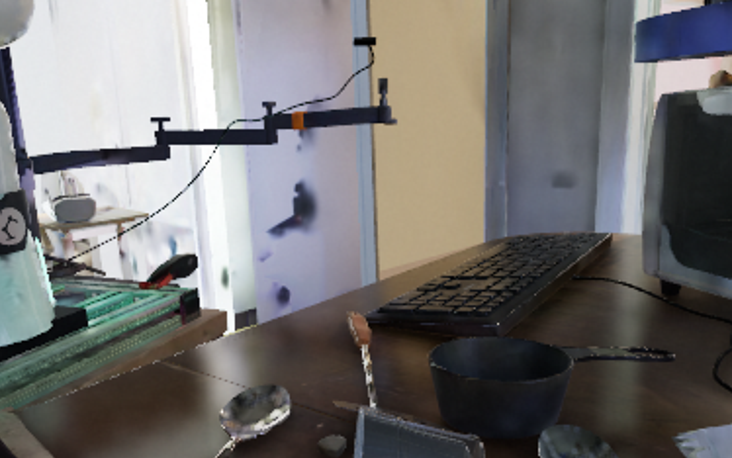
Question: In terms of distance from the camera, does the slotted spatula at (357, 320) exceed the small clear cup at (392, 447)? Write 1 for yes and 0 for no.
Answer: 1

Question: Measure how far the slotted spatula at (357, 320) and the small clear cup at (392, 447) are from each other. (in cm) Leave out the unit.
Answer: 30.6

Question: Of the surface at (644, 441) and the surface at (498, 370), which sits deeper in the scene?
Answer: surface at (498, 370)

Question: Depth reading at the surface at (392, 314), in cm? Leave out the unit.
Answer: 63.7

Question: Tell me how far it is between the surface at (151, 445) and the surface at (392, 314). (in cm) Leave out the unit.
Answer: 29.8

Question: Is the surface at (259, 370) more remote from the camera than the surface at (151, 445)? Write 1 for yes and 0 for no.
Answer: 1

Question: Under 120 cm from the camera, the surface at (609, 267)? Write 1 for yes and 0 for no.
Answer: 1

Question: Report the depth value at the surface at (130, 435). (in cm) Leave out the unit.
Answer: 40.8

